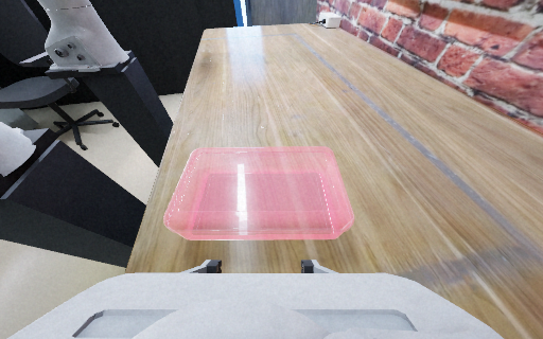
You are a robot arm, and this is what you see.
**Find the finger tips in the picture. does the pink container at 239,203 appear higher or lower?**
Higher

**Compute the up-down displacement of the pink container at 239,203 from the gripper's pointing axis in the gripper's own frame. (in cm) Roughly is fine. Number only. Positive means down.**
-6

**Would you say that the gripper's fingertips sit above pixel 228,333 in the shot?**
Yes

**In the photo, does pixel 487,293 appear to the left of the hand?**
No

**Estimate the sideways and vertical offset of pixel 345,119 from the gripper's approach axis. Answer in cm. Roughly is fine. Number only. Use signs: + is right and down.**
(18, -24)

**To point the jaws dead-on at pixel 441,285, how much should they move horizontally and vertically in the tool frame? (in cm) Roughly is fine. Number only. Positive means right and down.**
(19, 3)

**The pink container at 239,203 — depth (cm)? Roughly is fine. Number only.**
18

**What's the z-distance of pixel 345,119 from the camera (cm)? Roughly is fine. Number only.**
37

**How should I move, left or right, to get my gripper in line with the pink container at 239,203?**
left

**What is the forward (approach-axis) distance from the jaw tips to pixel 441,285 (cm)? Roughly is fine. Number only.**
2

